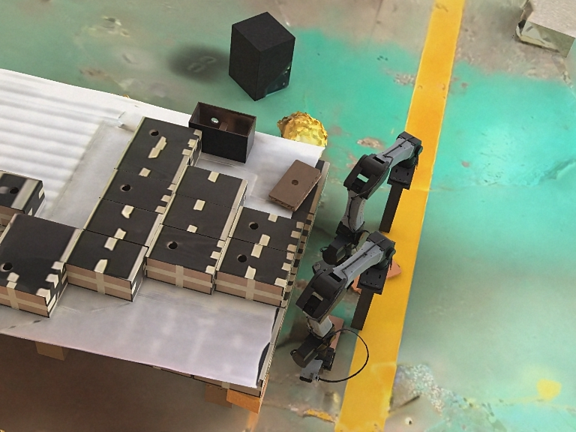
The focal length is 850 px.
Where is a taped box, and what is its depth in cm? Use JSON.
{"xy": [112, 212], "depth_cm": 267.7}
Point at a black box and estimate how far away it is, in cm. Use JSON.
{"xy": [255, 55], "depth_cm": 344.5}
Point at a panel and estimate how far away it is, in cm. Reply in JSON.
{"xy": [286, 190], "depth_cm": 294.1}
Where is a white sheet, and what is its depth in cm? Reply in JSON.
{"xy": [101, 325], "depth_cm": 254.1}
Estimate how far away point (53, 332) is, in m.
2.507
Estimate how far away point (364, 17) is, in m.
4.069
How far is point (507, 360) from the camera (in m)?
2.917
